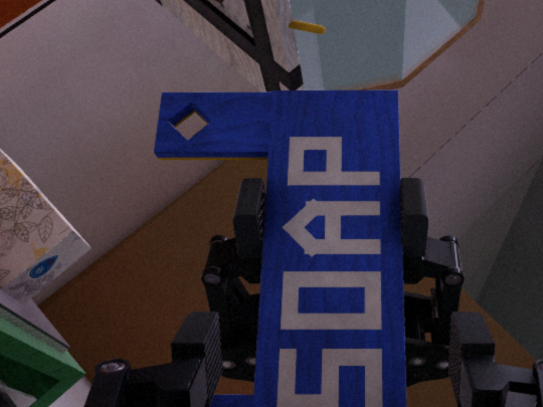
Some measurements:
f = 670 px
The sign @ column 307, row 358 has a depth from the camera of 0.20m.
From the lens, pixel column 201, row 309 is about 1.06m away.
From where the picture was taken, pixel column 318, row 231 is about 0.21m away.
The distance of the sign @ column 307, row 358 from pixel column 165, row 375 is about 0.06m.
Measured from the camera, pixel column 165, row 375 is 0.15m away.
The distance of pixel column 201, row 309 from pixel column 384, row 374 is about 0.89m.
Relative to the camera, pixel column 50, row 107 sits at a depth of 0.81m.
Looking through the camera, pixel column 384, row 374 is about 0.19m away.
